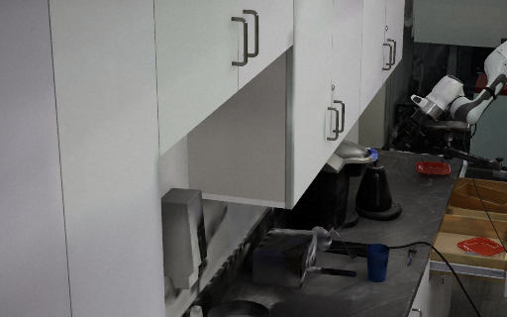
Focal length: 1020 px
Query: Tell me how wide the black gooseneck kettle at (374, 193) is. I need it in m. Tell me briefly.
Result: The width of the black gooseneck kettle at (374, 193) is 0.13m.
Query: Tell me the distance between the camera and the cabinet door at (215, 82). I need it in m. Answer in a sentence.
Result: The estimated depth of the cabinet door at (215, 82) from the camera is 2.19m.
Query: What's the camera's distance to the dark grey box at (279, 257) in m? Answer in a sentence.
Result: The dark grey box at (279, 257) is at a depth of 3.42m.
